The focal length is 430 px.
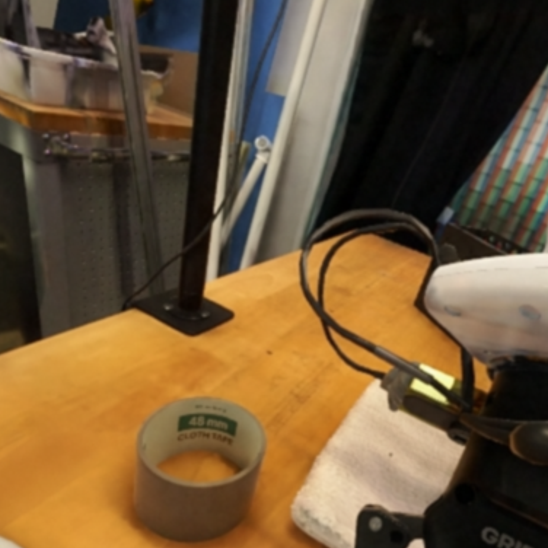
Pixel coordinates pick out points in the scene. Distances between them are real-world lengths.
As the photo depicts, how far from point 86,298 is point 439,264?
1114mm

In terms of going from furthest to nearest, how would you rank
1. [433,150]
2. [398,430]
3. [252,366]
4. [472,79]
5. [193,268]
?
1. [433,150]
2. [472,79]
3. [193,268]
4. [252,366]
5. [398,430]

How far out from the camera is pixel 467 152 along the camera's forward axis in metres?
0.964

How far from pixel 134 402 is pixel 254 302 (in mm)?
235

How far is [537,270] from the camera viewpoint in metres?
0.130

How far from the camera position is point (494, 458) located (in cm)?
15.0

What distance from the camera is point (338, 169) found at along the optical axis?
1133 mm

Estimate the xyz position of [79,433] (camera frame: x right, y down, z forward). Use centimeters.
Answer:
(-13.7, 11.8, 30.5)

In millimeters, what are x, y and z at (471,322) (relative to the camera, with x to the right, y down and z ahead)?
(78, 21, 158)

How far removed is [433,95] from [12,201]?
38.90 inches

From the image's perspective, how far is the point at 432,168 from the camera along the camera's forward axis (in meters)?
1.010

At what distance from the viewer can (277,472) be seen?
0.973 feet

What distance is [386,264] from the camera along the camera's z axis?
0.811 metres

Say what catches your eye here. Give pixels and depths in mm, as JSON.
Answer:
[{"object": "tape roll", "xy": [174, 503], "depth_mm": 225}]

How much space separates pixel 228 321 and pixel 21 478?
0.853 ft

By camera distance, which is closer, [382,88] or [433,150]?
[433,150]

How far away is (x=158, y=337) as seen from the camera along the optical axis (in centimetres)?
43.7

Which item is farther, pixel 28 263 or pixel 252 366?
pixel 28 263
